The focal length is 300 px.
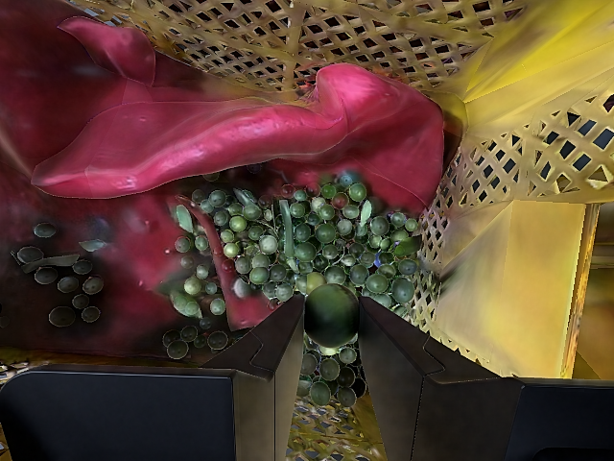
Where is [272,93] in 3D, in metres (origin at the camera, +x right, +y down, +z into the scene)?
(-0.038, -0.151, 0.334)

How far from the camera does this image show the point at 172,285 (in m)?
0.355

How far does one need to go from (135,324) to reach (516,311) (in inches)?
14.32

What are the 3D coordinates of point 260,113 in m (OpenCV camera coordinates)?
(-0.031, -0.077, 0.198)

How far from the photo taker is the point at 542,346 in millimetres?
179

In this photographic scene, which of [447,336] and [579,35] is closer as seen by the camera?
[579,35]

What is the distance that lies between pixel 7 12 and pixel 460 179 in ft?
1.320

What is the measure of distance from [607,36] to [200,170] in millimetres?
268

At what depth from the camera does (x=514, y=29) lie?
7.82 inches

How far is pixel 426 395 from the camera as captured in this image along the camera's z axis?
0.056 metres

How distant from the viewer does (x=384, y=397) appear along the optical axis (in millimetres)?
77

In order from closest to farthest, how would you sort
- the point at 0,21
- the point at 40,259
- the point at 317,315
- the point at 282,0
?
1. the point at 317,315
2. the point at 282,0
3. the point at 0,21
4. the point at 40,259

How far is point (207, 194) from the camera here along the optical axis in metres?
0.363

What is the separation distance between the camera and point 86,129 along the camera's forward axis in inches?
10.69

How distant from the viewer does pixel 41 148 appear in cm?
27.3

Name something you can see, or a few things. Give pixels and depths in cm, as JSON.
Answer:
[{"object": "calamansi", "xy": [374, 283], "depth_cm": 31.2}, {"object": "yellow crate", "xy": [535, 254], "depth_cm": 19.5}]

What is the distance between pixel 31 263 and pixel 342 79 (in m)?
0.362

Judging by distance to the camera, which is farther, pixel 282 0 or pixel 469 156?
pixel 469 156
